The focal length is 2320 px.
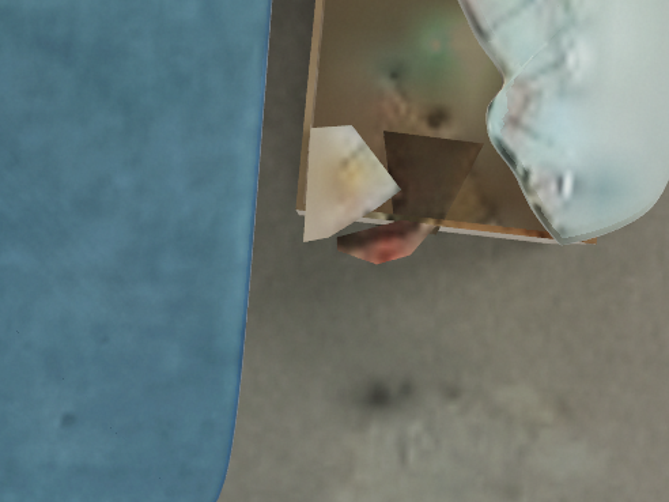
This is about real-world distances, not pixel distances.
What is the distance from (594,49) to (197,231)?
1.537ft

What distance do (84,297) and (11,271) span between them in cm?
3.0

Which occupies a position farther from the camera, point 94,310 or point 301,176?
point 301,176

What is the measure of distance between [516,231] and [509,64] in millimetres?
100

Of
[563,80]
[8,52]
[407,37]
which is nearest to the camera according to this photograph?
[8,52]

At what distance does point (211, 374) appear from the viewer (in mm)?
880

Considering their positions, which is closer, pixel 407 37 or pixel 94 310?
pixel 94 310

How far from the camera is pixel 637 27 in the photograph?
4.244 ft

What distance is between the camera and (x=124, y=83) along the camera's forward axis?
0.88 m

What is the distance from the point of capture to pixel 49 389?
0.88 m

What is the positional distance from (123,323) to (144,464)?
0.05 m

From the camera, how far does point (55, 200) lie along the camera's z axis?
0.88m

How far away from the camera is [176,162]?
34.62 inches

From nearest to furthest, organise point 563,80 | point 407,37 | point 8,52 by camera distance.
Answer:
1. point 8,52
2. point 563,80
3. point 407,37

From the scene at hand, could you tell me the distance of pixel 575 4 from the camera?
129.1 centimetres

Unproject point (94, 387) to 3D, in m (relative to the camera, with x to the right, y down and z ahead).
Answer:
(-0.091, 0.052, 0.879)

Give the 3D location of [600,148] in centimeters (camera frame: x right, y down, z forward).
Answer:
(14.9, -5.7, 129.6)

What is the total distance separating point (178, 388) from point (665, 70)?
509 mm

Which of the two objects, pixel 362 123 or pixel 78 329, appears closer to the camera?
pixel 78 329

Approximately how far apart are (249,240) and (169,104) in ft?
0.20

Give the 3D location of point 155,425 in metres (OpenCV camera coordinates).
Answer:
(-0.068, 0.066, 0.880)

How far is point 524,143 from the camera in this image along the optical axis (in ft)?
4.28

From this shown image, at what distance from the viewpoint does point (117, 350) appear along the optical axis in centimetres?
87.9
